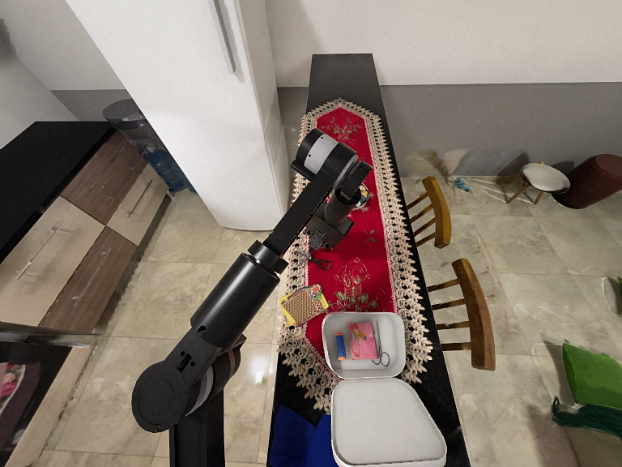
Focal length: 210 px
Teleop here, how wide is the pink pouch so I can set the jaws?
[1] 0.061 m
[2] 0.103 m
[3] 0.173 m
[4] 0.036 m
1
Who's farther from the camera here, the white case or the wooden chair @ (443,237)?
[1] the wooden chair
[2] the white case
1
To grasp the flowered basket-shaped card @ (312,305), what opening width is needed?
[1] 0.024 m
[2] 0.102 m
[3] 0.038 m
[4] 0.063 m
2
